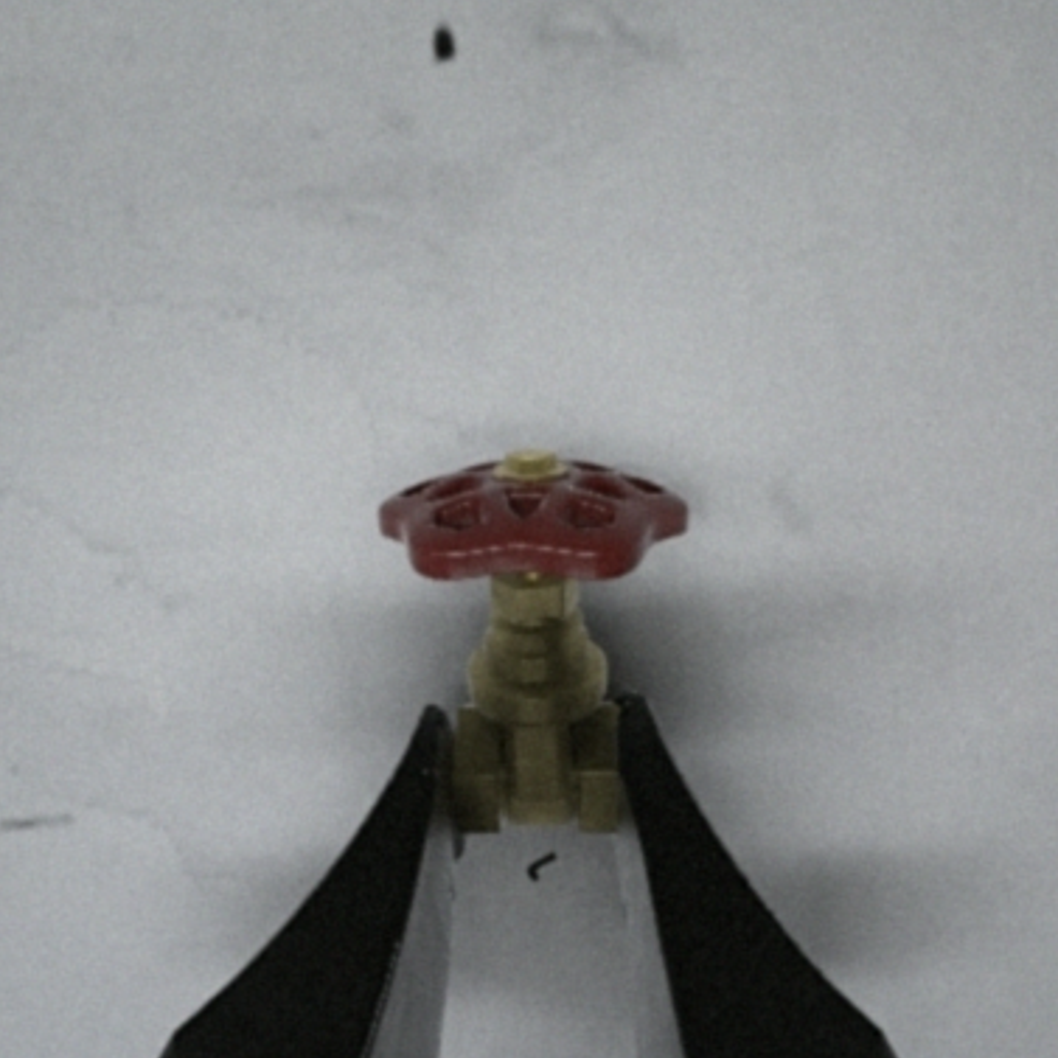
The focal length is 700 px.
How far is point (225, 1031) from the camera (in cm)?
7.5
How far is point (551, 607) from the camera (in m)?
0.119
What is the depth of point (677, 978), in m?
0.083
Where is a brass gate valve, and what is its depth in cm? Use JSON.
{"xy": [512, 739], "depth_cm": 12.2}
